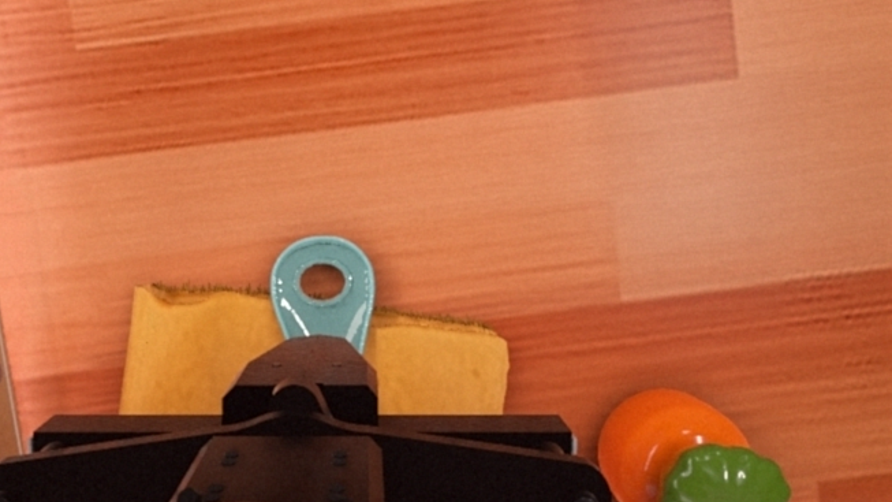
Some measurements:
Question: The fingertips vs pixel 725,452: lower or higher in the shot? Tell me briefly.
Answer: The fingertips are higher in the shot.

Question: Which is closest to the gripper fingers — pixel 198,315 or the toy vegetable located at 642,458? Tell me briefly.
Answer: Should be pixel 198,315.

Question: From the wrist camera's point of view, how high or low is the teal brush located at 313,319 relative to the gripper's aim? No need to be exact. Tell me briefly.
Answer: Moving 1 cm up aligns it.

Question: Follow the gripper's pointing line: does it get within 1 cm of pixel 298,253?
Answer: nope

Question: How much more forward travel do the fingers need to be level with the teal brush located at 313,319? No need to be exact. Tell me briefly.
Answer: 3 cm in the pointing direction.

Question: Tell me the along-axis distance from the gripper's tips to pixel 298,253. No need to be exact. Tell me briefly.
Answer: Something like 3 cm.

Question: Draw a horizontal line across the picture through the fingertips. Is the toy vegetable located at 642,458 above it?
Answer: Nope.

